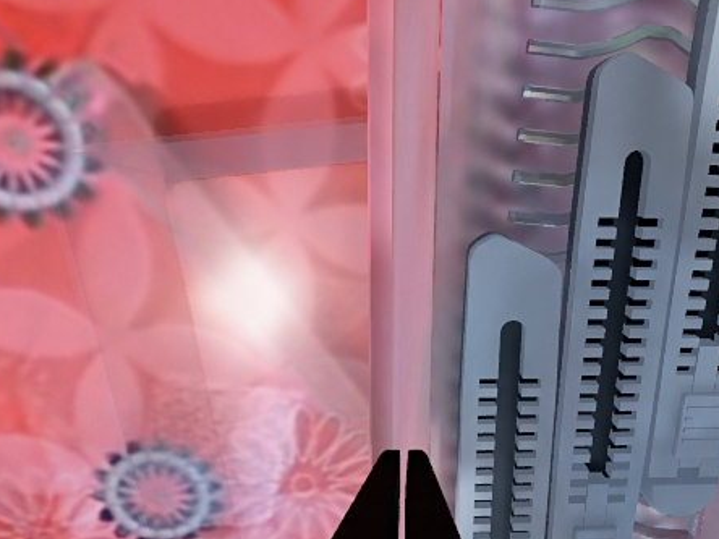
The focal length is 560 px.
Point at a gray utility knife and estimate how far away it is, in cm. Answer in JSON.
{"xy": [519, 436], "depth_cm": 14.3}
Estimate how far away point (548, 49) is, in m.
0.127
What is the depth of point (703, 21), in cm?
12.2
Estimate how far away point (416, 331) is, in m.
0.126
